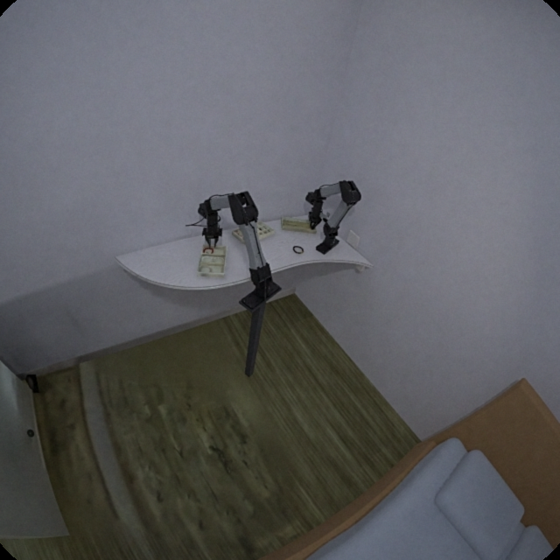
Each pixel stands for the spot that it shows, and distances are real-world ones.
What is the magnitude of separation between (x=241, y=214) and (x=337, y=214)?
64.2 centimetres

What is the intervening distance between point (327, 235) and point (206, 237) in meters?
0.692

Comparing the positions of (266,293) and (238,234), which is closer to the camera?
(266,293)

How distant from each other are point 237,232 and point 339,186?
2.133 ft

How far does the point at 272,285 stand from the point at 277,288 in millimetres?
29

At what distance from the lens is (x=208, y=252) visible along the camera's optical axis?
54.60 inches

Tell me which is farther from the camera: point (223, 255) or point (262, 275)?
point (223, 255)

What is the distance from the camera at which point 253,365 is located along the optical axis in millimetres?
1641

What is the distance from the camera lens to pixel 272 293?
122.0 centimetres

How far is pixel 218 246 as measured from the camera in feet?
4.614

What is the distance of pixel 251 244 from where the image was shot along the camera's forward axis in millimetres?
1067

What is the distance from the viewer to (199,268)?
1267mm

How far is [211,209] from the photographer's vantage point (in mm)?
1170

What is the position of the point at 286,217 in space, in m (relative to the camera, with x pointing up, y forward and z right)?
(0.423, 1.757, 0.044)

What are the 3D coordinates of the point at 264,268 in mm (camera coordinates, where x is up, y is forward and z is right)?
(50, 1115, -65)

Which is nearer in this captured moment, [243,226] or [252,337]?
[243,226]

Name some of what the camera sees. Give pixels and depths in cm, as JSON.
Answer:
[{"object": "beige necklace tray", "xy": [305, 227], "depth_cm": 171.3}, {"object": "beige bracelet tray", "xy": [205, 270], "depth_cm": 127.8}]

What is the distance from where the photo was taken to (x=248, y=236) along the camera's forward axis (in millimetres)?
1059
